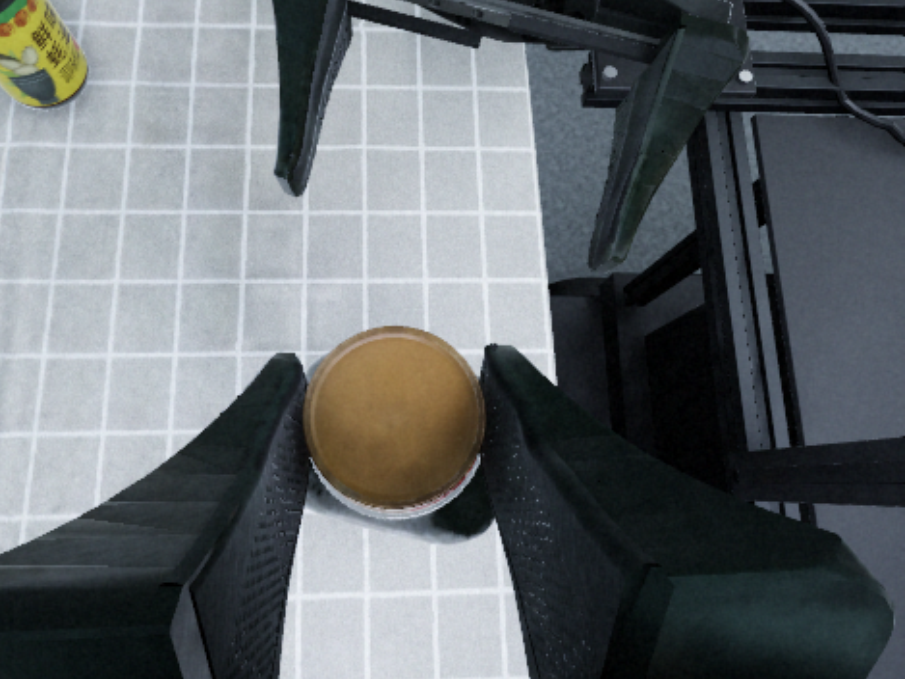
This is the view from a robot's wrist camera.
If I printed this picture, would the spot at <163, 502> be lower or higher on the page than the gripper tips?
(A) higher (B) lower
B
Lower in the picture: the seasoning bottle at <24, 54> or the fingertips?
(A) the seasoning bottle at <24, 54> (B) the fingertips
B
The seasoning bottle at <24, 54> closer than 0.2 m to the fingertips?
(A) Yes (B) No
B
